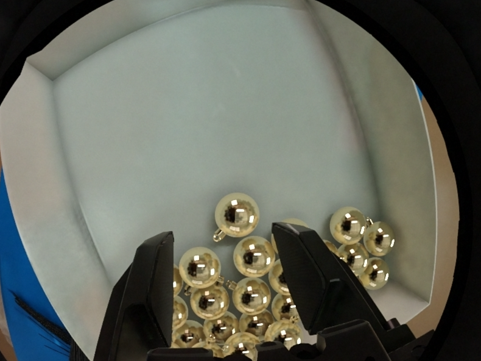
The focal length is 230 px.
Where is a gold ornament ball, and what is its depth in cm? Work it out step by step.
Position in the image: (243, 211)
Edge pixels: (236, 192), (236, 237)
Span in the image = 237 − 192 = 45 px
Actual span ≈ 3.0 cm
Distance from the camera = focal length × actual span / span in the image = 230 × 3.0 / 45 = 15.3 cm
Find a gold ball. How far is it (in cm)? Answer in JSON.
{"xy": [344, 218], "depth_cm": 16.1}
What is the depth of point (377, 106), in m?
0.141
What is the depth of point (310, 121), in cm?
16.5
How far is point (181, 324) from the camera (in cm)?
16.8
